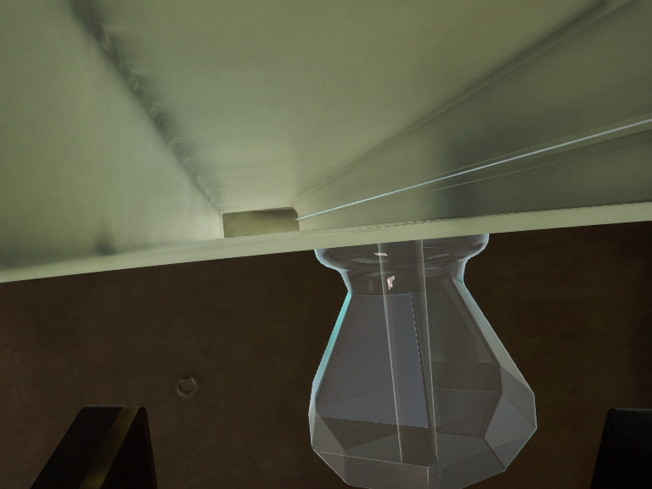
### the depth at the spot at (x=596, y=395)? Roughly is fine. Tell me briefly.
The depth is 65 cm.

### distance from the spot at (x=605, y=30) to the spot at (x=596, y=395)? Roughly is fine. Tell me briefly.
It's about 67 cm.

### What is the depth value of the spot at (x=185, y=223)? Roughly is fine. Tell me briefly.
About 14 cm from the camera.

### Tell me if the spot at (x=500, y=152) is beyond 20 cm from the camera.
Nope

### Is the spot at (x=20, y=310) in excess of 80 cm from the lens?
Nope

